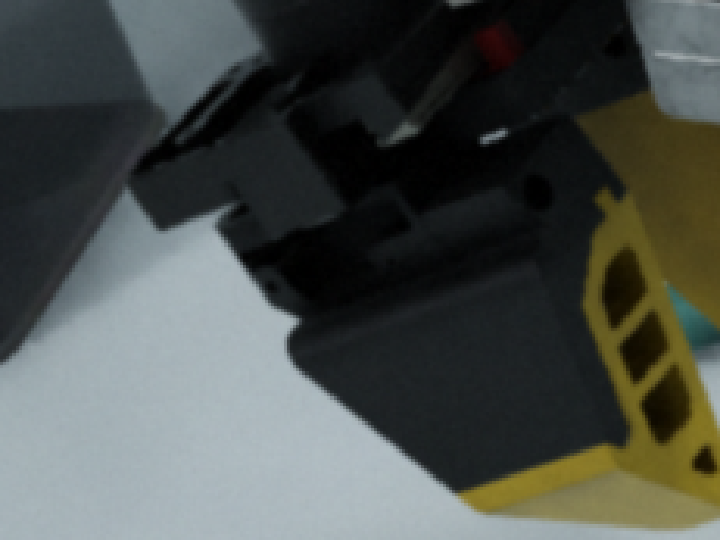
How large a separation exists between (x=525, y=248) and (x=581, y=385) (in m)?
0.024

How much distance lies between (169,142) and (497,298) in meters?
0.064

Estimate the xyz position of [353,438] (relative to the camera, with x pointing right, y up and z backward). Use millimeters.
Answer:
(-1, -29, -1350)

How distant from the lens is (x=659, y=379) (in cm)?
120.6

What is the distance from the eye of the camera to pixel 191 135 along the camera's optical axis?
1.209 metres

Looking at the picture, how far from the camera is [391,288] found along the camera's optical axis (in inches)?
47.65

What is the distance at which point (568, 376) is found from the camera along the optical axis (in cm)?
119.1

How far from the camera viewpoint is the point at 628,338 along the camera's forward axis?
121.1cm

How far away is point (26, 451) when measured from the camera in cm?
138.3

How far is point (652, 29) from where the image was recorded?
1.158 metres

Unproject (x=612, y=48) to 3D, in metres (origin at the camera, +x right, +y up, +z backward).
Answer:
(0.040, 0.035, -1.242)

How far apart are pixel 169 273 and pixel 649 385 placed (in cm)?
22.6

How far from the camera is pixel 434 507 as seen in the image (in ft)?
4.342

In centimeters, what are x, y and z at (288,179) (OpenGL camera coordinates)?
(-1.1, 1.4, -118.8)

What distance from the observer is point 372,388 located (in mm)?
1216
